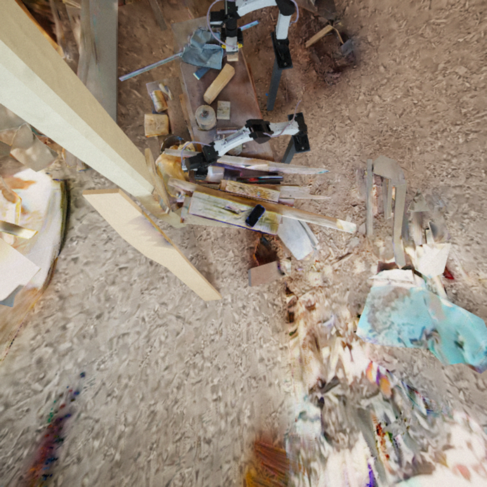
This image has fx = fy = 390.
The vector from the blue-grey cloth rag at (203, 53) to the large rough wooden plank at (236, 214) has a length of 0.89 m.
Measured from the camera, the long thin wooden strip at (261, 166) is 2.04 m away.
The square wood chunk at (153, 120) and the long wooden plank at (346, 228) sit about 1.18 m from each other.
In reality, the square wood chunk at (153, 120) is 0.13 m wide.
